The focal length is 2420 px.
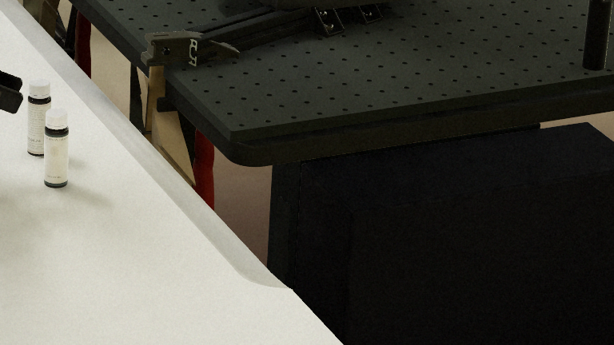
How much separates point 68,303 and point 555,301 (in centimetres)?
112.5

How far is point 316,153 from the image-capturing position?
8.303 feet

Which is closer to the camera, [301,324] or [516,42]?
[301,324]

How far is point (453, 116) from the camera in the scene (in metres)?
2.592

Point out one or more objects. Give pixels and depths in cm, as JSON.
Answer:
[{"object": "small bottle", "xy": [59, 138], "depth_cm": 238.5}]

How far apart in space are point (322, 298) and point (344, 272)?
84 mm

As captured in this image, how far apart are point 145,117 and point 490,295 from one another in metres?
0.653

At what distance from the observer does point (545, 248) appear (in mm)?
3135

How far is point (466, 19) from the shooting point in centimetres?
280.3

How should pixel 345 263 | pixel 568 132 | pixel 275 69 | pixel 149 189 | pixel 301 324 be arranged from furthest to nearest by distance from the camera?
pixel 568 132
pixel 345 263
pixel 275 69
pixel 149 189
pixel 301 324

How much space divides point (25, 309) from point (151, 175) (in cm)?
31.0

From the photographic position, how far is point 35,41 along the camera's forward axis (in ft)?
9.036

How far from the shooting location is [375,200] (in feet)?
9.879

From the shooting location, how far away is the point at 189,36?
2.624m

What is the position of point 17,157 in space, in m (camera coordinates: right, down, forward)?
(-0.296, -0.015, 2.469)

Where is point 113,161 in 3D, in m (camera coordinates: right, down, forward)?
(-0.198, -0.011, 2.473)

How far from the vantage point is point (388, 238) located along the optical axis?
3.019 meters

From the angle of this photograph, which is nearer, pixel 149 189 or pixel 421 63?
pixel 149 189
